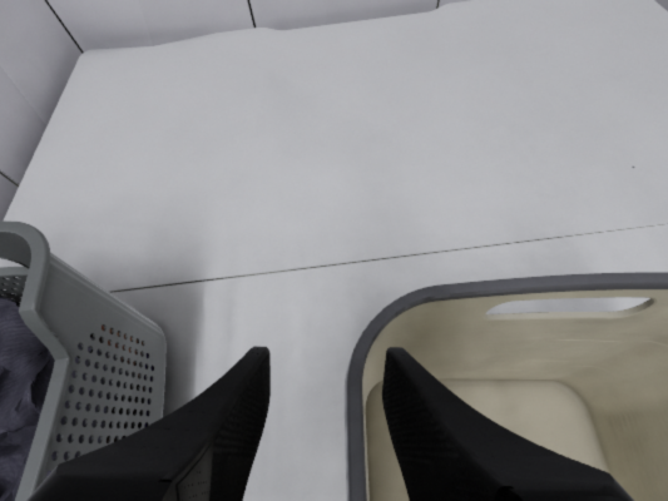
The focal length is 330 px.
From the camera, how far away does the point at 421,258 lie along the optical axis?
415mm

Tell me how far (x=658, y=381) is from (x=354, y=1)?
79.5 centimetres

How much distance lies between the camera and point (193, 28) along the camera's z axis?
68.4 centimetres

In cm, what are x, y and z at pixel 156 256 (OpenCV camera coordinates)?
(-24.0, 0.8, 43.5)

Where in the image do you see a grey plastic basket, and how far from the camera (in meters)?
(73,318), 0.234 meters

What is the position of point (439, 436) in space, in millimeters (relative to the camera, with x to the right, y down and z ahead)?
(23, 40, 71)

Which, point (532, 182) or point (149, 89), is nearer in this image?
point (532, 182)

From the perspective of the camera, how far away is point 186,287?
0.411 meters

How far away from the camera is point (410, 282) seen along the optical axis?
40.0 centimetres

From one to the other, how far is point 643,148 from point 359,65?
470 millimetres

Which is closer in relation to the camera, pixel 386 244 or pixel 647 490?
pixel 647 490

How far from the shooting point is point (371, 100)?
22.37 inches

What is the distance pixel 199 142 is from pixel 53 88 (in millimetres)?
382

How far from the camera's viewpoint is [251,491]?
1.000 ft

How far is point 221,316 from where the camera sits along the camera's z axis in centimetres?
39.0

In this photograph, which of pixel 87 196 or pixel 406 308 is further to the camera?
pixel 87 196

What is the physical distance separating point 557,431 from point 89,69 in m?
0.962

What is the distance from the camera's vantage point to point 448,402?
0.263 feet
